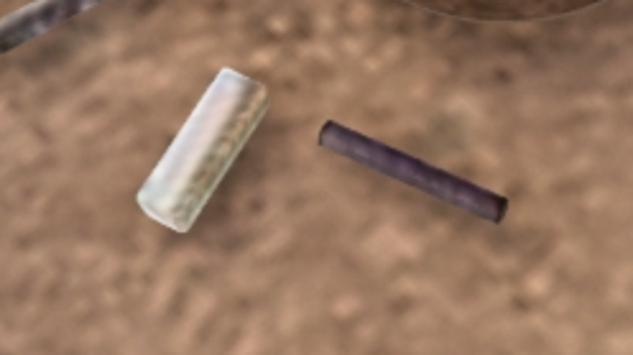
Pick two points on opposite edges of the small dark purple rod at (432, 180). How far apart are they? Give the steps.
Physical span ≈ 2.8 cm
Opposite edges: (320, 130), (504, 212)
Apparent span = √((504 − 320)² + (212 − 130)²) = 201 px
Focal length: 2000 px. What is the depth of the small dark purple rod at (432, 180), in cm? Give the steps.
Depth = focal length × physical span / apparent span = 2000 × 2.8 / 201 = 27.9 cm
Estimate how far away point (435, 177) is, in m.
0.266
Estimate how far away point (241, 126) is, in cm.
26.8
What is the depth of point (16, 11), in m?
0.278
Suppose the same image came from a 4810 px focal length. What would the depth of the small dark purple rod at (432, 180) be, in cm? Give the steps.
Depth = focal length × physical span / apparent span = 4810 × 2.8 / 201 = 67.0 cm
